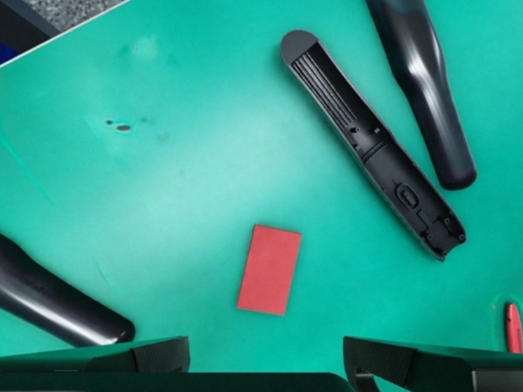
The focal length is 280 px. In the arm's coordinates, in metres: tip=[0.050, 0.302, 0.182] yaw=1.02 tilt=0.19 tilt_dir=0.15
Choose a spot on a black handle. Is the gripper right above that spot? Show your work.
Black handle: at (427, 77)
Spot straight below the gripper: (245, 262)
Error right in the image ≈ 0.147 m
Error up in the image ≈ 0.152 m
Image right, in the arm's axes = (cos(yaw), sin(yaw)) = (cos(1.02), sin(1.02)) = (0.523, 0.852)
Image up, in the arm's axes = (-sin(yaw), cos(yaw)) = (-0.852, 0.523)
Move = error right · image right + error up · image up = 0.147 · (0.523, 0.852) + 0.152 · (-0.852, 0.523) = (-0.053, 0.205) m
Goal = tip + move = (0.050, 0.302) + (-0.053, 0.205) = (-0.003, 0.507) m
Length of the move = √((-0.053)² + 0.205²) = 0.212 m
Lined up (within 0.02 m)? 0.212 ≥ 0.02, so no
